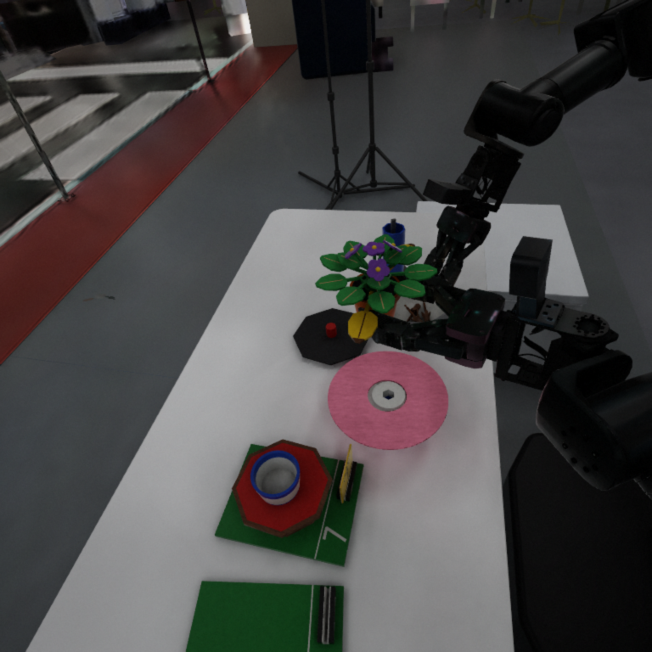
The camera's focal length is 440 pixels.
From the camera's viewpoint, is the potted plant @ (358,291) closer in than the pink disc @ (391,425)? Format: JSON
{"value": true}
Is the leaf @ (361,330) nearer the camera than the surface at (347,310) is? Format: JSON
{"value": true}
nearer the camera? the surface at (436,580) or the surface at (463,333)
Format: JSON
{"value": "surface at (463,333)"}
